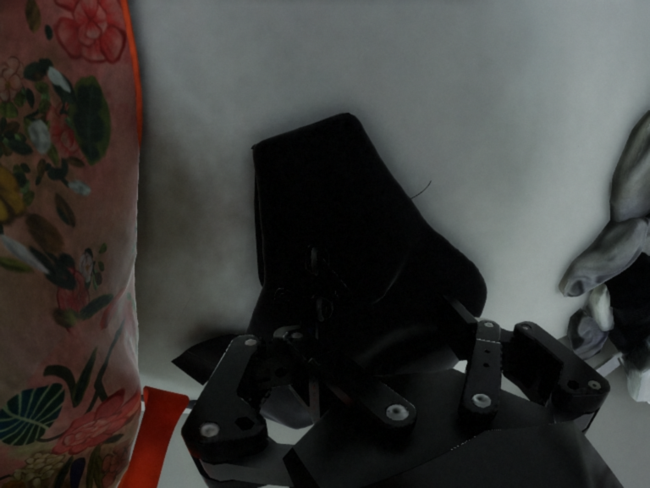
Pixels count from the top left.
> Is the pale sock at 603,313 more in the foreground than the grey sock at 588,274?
no
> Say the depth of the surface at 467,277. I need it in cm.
17.2 cm
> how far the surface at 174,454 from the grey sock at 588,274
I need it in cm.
72.3 cm
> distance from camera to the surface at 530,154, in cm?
12.8 cm
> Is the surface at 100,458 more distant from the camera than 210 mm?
no
